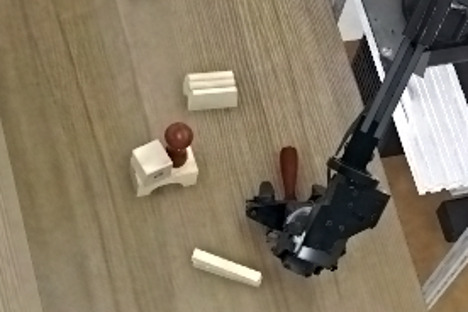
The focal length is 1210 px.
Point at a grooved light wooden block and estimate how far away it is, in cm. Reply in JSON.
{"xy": [226, 99], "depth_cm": 125.2}
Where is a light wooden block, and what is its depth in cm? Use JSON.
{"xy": [160, 167], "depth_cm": 116.9}
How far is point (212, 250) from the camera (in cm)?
120.9
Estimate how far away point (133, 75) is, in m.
1.268
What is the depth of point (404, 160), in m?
1.908
